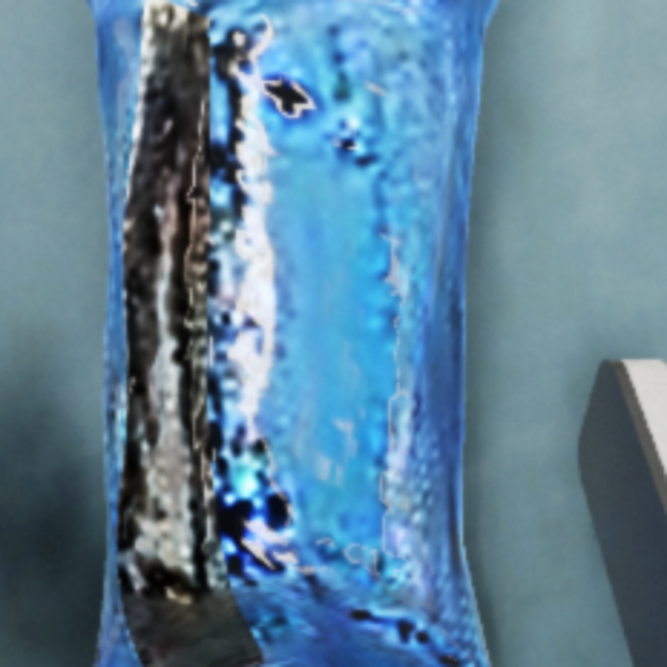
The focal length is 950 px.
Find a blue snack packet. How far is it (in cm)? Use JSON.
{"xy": [228, 472], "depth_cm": 11.4}
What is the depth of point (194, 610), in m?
0.120
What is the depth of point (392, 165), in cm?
11.4
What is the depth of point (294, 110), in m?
0.113
